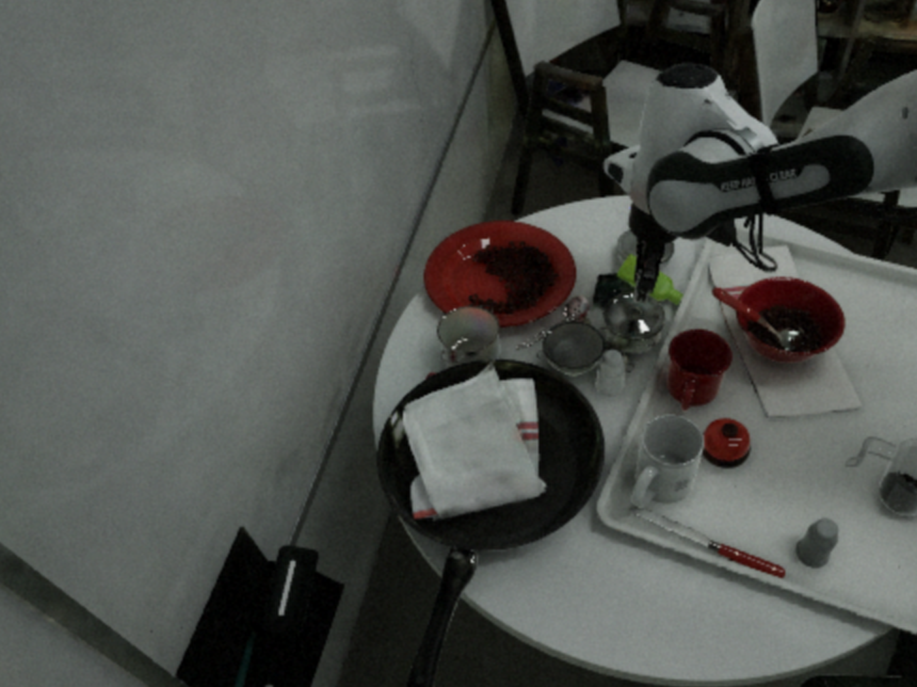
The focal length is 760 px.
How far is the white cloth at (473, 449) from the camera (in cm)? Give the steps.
Actual span ≈ 17.4 cm
Edge pixels: (466, 380), (480, 509)
Apparent span = √((480 − 466)² + (509 − 380)²) = 130 px
Distance = focal length × actual span / apparent span = 760 × 17.4 / 130 = 101.7 cm
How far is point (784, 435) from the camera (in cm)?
110.3
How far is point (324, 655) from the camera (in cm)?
142.4
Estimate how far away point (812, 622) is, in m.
0.941
